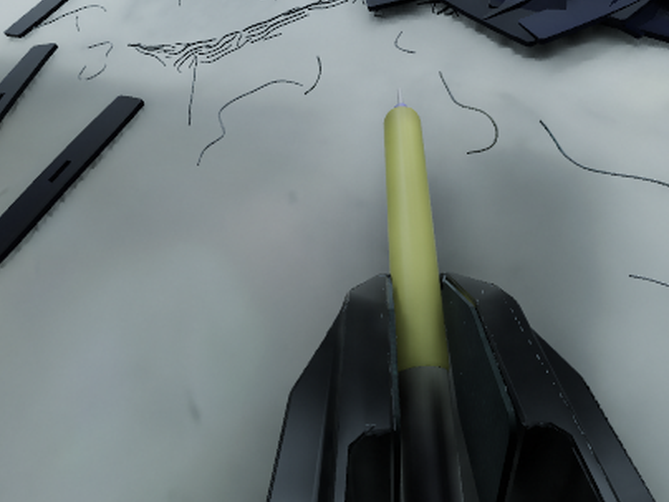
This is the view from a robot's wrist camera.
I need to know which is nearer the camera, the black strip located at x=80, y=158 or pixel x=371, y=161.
pixel x=371, y=161
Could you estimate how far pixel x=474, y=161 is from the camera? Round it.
14 cm
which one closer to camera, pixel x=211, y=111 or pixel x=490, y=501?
pixel x=490, y=501
